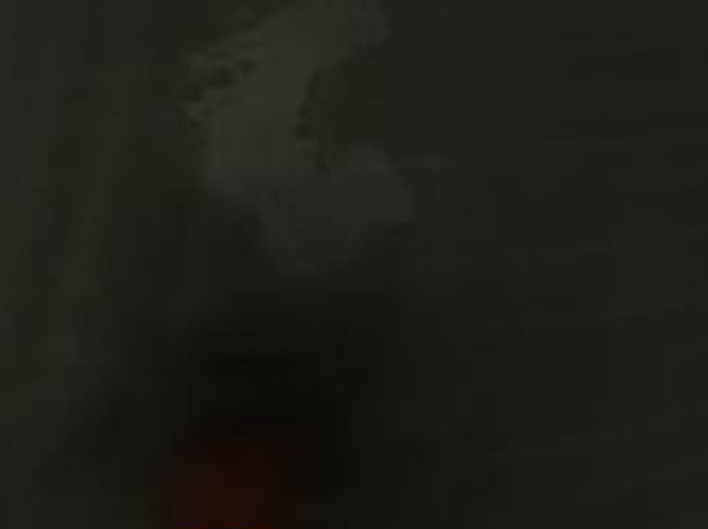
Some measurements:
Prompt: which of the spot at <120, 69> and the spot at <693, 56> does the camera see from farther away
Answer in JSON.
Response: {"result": "spot at <693, 56>"}

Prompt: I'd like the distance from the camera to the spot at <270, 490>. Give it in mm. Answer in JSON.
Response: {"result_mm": 132}

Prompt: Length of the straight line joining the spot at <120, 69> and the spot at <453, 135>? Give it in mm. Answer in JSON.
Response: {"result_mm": 67}

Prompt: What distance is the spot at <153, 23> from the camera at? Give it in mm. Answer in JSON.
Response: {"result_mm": 137}

